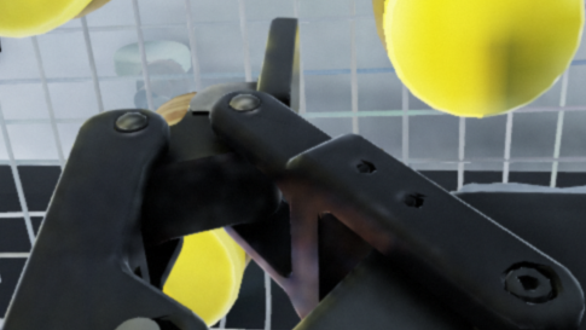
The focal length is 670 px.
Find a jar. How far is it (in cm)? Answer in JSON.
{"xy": [444, 19], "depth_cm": 21.3}
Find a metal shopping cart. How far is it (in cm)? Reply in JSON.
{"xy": [163, 69], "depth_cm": 64.8}
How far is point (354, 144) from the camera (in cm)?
9.6
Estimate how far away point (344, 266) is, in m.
0.104
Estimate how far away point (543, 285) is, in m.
0.074
